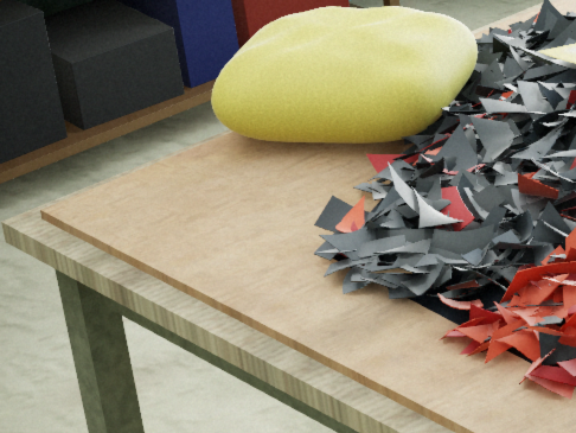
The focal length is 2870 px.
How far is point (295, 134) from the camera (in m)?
4.800
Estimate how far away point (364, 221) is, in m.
4.490
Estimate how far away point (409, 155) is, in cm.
469.6
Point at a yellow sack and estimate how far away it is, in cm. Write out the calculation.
Location: (404, 57)
Edge pixels: (219, 74), (471, 74)
Span in the image = 471 - 219 = 252 px
True span ≈ 42.6 cm
Depth = focal length * true span / span in the image = 2870 * 42.6 / 252 = 485.2 cm
